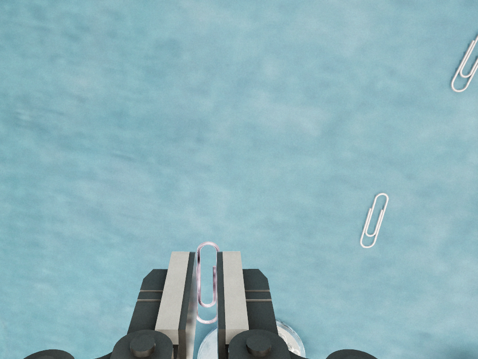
**Question:** which way to nudge the arm for the silver paperclip seen at <466, 58>, left or right
**Answer:** Right.

**Question:** I need the approach-axis distance from the fingertips to the silver paperclip seen at <466, 58>.
**Answer:** 3.5 inches.

**Question:** in gripper frame, up/down to the silver paperclip seen at <466, 58>?
**Answer:** 2.1 inches up.

